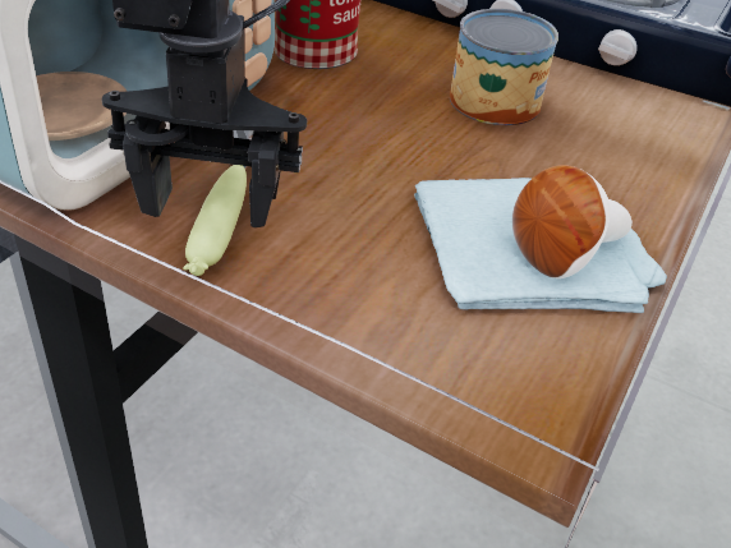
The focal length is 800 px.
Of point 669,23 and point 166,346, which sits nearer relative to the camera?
point 669,23

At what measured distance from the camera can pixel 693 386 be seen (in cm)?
135.5

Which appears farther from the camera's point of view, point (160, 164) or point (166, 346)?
point (166, 346)

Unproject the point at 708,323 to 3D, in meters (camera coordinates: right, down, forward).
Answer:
(0.605, 0.087, 1.468)

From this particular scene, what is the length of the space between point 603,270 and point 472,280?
75 mm

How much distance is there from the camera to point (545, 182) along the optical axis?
16.76 inches

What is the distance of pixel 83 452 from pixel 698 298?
1.193m

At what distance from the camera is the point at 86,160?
1.494ft

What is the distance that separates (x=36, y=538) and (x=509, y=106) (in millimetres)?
839

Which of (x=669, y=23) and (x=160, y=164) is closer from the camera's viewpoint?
(x=160, y=164)

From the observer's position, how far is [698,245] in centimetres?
44.1

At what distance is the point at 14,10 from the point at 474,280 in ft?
0.868

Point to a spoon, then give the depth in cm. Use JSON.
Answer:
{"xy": [219, 222], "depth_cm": 43.9}

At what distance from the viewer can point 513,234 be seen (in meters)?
0.466

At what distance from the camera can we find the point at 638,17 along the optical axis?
0.613 meters

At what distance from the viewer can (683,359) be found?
55.02 inches

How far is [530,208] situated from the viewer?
42.8 cm

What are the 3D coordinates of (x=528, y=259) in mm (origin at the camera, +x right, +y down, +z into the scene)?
(88, -8, 445)
